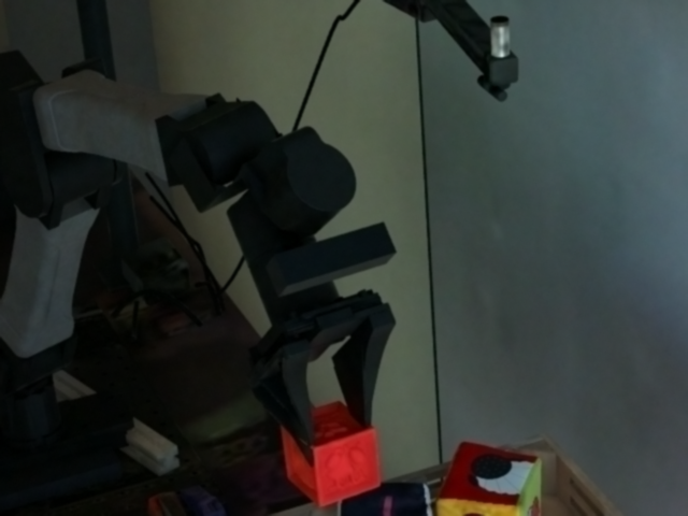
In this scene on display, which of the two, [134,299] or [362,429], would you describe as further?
[134,299]

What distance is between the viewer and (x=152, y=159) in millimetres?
1526

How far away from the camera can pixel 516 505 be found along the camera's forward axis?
1671mm

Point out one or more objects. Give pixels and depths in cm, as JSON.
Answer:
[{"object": "red block", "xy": [341, 453], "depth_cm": 148.2}]

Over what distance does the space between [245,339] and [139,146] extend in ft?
2.23

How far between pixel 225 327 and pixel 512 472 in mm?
599

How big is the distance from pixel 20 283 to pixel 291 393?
1.477 ft

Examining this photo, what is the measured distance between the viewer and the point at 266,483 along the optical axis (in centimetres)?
194.3

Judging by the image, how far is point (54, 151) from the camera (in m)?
1.67

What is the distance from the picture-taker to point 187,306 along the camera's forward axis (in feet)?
7.45

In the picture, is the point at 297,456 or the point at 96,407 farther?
the point at 96,407

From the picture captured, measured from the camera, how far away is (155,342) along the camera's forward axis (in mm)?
2202

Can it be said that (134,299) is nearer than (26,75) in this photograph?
Yes

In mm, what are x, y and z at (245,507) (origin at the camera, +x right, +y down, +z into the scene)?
(-98, 249, 1907)

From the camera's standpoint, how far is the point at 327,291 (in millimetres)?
1458

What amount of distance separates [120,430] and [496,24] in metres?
0.60

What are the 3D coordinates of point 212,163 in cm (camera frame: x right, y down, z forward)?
(-10.0, -7.2, 146.2)

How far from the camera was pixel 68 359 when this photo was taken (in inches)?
74.63
